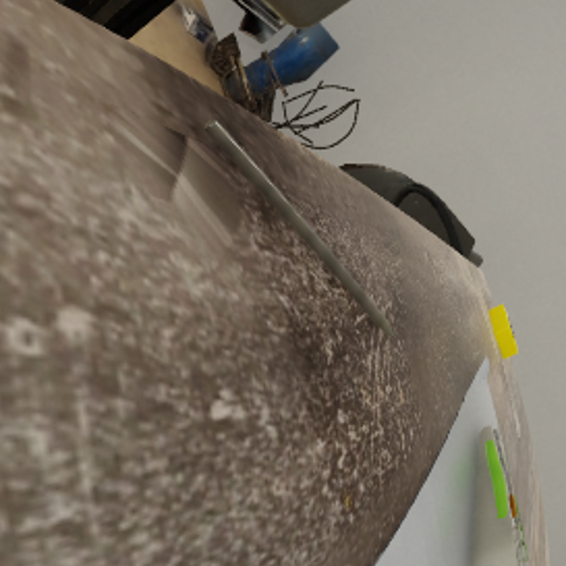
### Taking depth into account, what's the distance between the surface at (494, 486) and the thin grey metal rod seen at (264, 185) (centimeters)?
25.6

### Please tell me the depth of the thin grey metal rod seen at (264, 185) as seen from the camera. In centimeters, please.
14.8

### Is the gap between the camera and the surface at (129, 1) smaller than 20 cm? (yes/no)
No.

